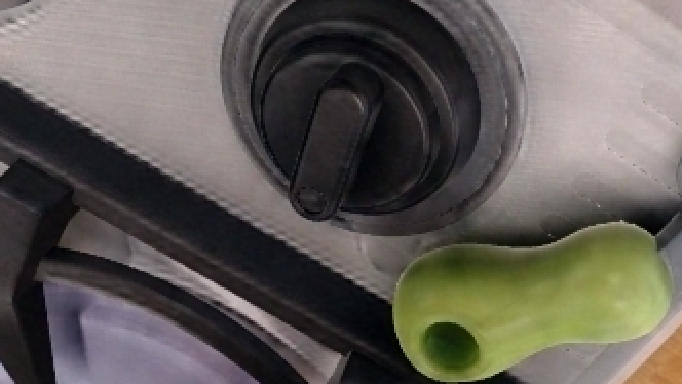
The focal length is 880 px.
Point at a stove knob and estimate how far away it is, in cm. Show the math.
Location: (319, 77)
Endpoints: (263, 146), (461, 50)
Apparent span = sqrt((461 - 263)^2 + (146 - 50)^2) = 220 px
Real span ≈ 3.3 cm
Distance from the camera = focal length * real span / apparent span = 880 * 3.3 / 220 = 13.2 cm
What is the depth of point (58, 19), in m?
0.144
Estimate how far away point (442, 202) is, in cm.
14.7
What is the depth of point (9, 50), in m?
0.149
